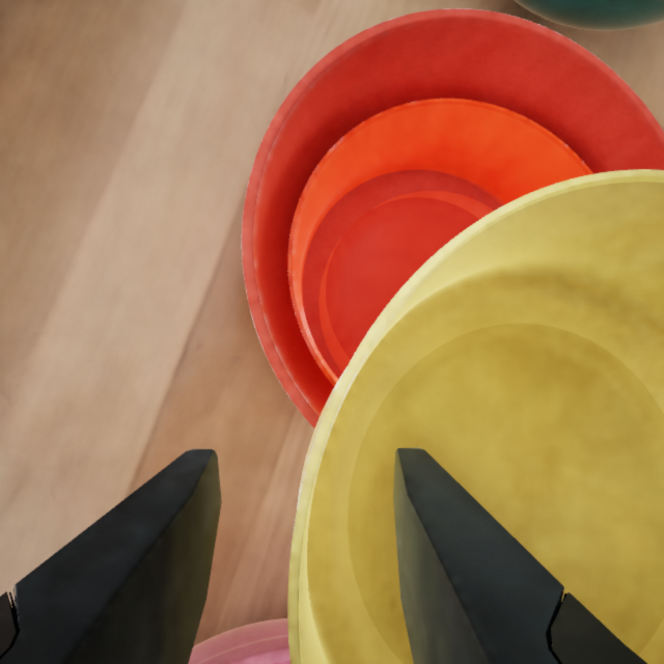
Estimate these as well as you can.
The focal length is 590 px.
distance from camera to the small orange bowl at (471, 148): 22 cm
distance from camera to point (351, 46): 16 cm
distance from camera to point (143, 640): 6 cm
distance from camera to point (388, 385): 12 cm
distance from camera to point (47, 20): 22 cm
